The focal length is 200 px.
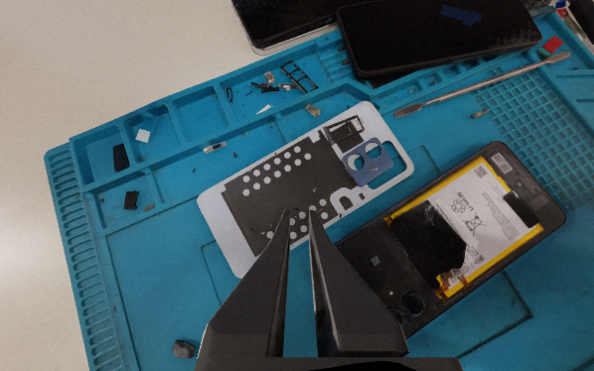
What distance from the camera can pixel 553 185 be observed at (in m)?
0.161

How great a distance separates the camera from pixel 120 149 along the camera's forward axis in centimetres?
16.2

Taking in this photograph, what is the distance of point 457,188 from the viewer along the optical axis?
14.8 centimetres

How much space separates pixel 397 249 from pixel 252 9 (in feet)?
0.769

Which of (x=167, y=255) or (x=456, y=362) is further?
(x=167, y=255)

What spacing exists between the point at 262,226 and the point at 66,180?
0.527ft

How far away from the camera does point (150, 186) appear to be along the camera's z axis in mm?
156

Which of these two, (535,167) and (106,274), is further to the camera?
(535,167)

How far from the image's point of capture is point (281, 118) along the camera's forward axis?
6.65 inches

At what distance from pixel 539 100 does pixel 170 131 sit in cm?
31.9

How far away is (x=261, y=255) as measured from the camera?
84 mm

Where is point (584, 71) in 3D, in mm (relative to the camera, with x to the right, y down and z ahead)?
(251, -99, 178)

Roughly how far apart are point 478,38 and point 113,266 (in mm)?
340

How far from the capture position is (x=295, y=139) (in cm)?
16.3

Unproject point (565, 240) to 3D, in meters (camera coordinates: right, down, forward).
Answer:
(0.201, 0.042, 0.150)

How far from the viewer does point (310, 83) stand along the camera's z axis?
0.591ft

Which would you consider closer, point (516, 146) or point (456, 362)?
point (456, 362)
